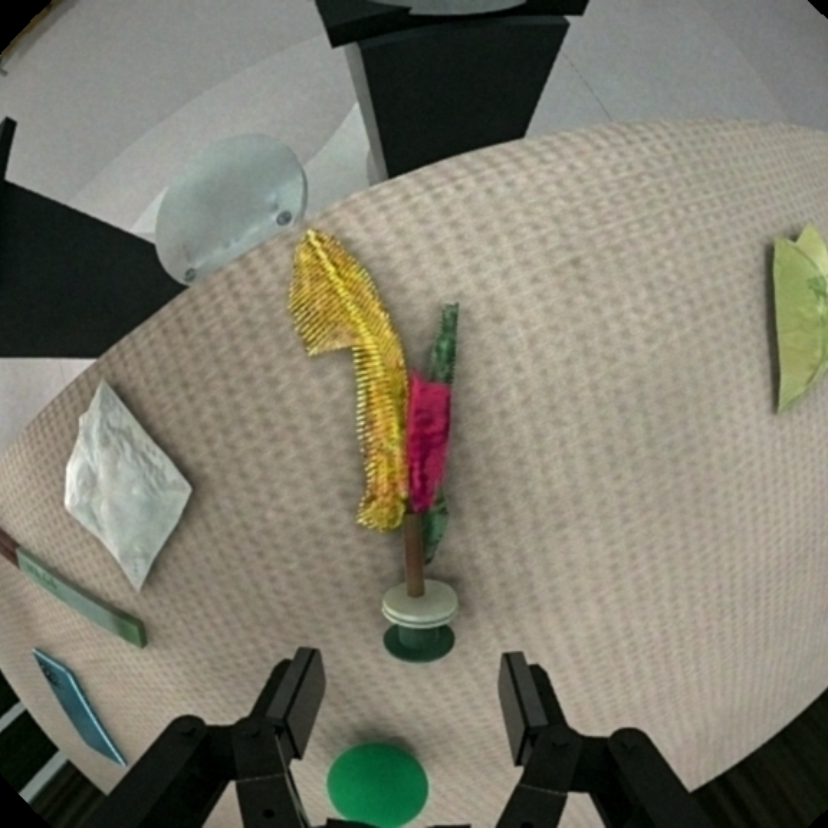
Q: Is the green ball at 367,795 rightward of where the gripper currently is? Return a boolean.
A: false
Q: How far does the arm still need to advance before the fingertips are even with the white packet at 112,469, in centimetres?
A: approximately 5.4 cm
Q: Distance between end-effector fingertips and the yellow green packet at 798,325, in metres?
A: approximately 0.262 m
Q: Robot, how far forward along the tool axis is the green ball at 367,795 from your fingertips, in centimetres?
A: approximately 1.1 cm
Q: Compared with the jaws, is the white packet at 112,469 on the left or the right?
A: left
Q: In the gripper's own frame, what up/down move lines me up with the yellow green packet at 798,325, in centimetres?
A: up: 13.8 cm
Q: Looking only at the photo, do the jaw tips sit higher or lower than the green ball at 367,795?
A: higher
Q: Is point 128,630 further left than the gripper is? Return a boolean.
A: true
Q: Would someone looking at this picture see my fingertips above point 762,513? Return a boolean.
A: false
